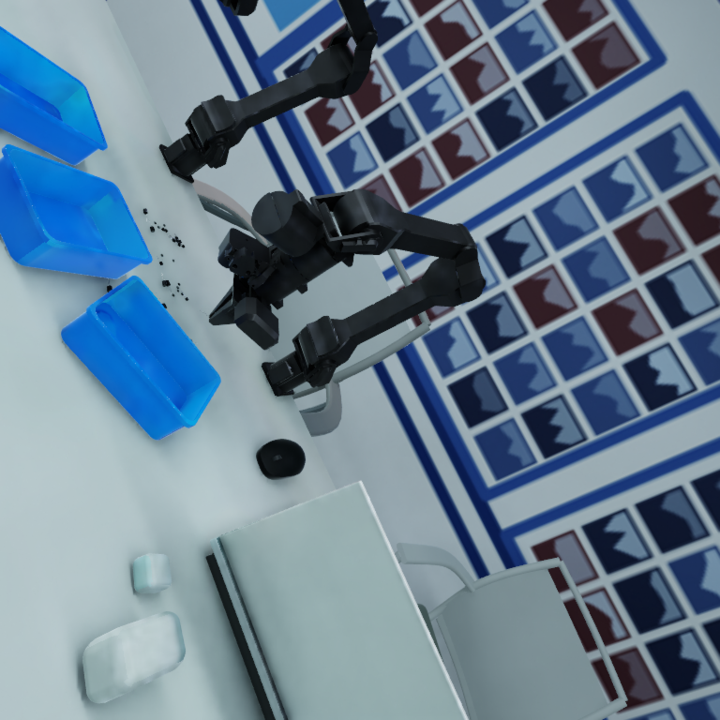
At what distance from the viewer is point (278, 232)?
650 mm

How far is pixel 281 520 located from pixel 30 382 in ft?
0.90

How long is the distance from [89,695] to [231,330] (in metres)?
0.61

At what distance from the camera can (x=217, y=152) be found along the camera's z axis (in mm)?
1033

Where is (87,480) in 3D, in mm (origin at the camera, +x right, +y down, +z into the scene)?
(-261, 116, 547)

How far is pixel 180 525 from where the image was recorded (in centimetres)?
62.7

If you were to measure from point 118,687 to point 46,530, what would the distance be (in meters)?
0.14

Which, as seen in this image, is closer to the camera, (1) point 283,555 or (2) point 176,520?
(1) point 283,555

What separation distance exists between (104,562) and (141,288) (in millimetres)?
326

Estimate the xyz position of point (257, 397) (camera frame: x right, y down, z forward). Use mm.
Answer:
(-166, 60, 925)

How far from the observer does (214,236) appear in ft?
3.56

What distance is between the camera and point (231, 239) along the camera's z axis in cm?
70.8

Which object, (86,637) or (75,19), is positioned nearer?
(86,637)

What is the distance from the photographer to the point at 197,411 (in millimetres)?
673

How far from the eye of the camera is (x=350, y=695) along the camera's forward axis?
0.51 meters

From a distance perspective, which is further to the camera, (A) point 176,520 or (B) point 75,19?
(B) point 75,19

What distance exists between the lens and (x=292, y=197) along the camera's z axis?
0.65 metres
